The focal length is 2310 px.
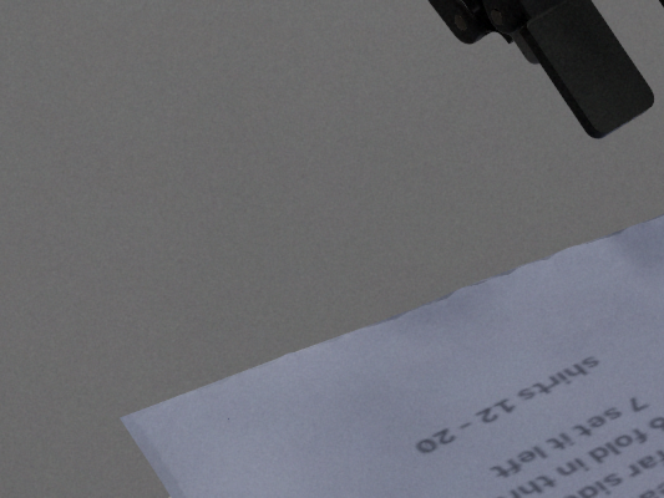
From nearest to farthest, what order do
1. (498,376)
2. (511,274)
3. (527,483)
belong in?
(527,483), (498,376), (511,274)

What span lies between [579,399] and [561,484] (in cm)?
3.6

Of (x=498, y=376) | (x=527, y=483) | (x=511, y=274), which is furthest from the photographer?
(x=511, y=274)

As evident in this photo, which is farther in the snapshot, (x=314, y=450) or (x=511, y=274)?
(x=511, y=274)

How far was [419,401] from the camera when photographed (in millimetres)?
646

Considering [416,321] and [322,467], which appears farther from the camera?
[416,321]

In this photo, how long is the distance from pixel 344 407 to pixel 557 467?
0.231 feet

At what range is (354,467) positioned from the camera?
628 mm

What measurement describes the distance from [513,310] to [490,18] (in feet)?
0.285

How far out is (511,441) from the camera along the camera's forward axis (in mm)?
624

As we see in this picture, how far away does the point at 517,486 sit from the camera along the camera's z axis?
0.608 meters

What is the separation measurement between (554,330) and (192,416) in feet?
0.351

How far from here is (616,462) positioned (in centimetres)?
60.8

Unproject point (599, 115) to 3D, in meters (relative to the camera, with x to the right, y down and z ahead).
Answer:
(0.074, -0.037, 0.636)

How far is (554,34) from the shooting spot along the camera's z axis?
2.096 ft

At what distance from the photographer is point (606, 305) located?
0.666 meters

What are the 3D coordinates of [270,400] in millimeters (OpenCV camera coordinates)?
(-17, 43, 661)

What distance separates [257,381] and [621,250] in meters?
0.115

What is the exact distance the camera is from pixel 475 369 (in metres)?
0.653

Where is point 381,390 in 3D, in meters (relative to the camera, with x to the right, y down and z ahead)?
(0.014, 0.040, 0.654)

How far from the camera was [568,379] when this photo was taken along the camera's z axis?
641 millimetres

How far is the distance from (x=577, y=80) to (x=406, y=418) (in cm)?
10.5
